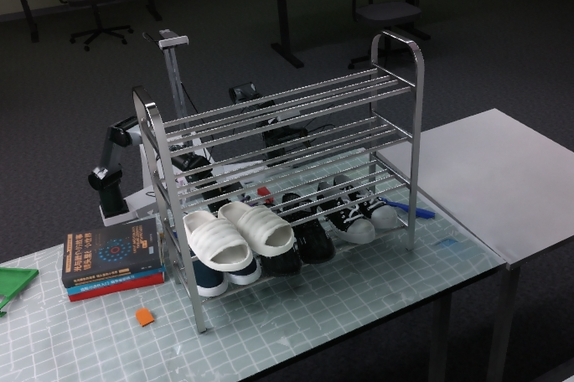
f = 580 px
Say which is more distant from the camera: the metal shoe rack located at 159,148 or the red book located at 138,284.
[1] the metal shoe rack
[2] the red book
2
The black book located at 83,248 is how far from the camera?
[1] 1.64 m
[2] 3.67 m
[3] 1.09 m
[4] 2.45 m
1
